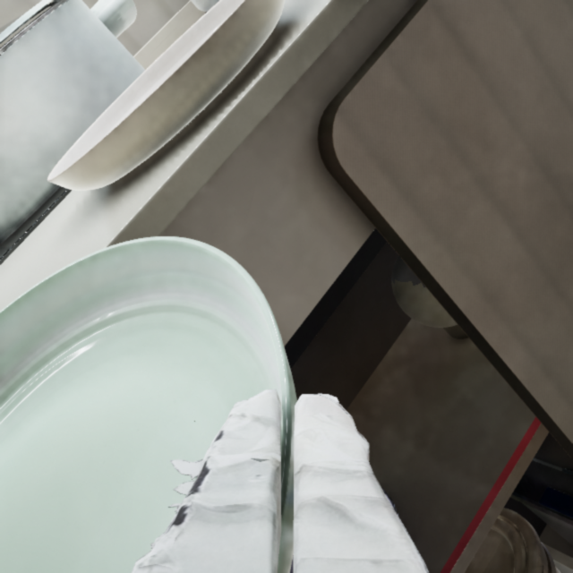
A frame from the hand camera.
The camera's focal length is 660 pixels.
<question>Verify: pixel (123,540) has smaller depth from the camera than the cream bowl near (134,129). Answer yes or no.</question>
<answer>Yes.</answer>
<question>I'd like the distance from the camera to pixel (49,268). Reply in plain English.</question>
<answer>Pixel (49,268) appears at a camera distance of 35.2 centimetres.</answer>
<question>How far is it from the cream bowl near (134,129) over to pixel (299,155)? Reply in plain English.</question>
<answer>The distance from the cream bowl near (134,129) to pixel (299,155) is 8.6 centimetres.</answer>
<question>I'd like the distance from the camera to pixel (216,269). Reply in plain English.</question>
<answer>The distance between the lens and pixel (216,269) is 19.4 centimetres.</answer>
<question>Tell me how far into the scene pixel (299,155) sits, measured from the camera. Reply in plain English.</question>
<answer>The camera sees pixel (299,155) at a depth of 35.3 centimetres.</answer>
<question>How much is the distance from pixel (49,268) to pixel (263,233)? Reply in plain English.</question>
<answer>The distance of pixel (49,268) from pixel (263,233) is about 11.6 centimetres.</answer>
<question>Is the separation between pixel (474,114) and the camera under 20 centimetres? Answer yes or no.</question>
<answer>No.</answer>
